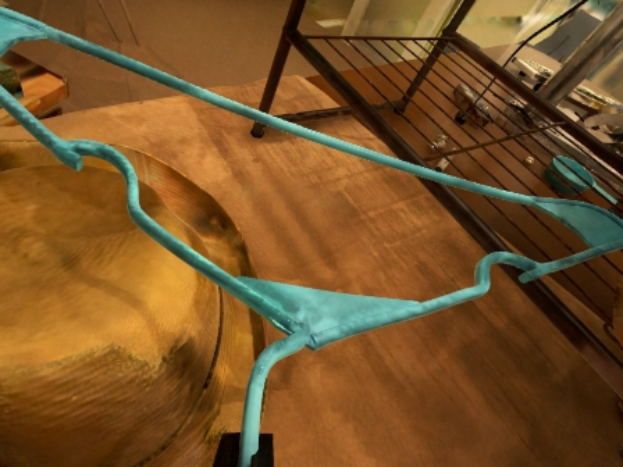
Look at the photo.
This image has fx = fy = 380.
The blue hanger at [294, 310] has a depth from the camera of 15.7 cm.
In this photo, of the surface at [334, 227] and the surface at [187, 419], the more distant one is the surface at [334, 227].
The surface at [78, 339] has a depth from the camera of 16.0 cm.
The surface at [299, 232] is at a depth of 41.4 cm.
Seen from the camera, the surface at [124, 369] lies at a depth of 17.6 cm.
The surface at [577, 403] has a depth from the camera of 41.6 cm.
